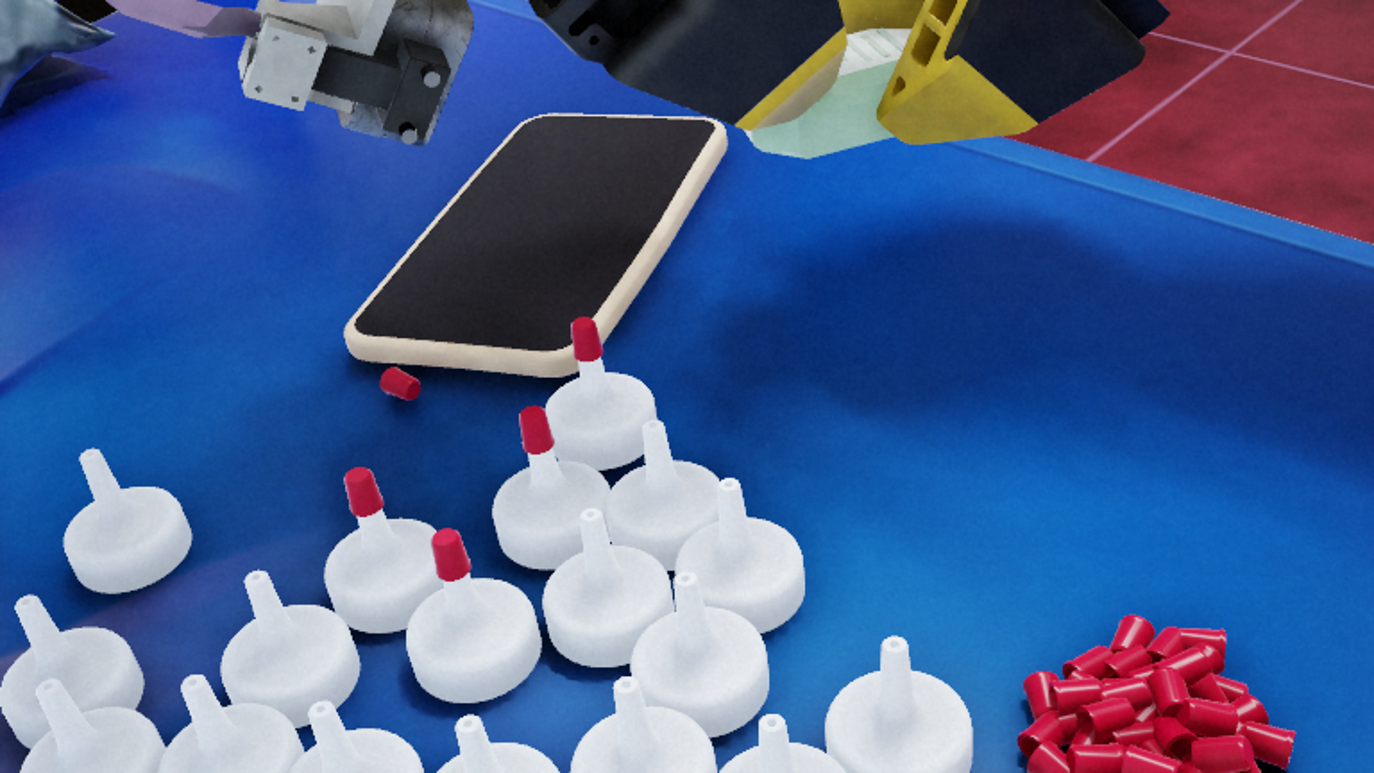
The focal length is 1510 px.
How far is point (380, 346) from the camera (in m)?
0.47
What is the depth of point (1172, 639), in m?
0.35
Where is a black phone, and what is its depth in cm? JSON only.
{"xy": [571, 253], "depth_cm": 50.3}
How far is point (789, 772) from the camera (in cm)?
31.0
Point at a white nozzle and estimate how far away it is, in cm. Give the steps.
Pixel: (308, 664)
Edge pixels: (237, 633), (357, 679)
Apparent size = √((357 - 237)² + (679 - 633)²) = 129 px
Actual size ≈ 3.3 cm
Depth = focal length × actual size / apparent size = 1510 × 3.3 / 129 = 38.6 cm
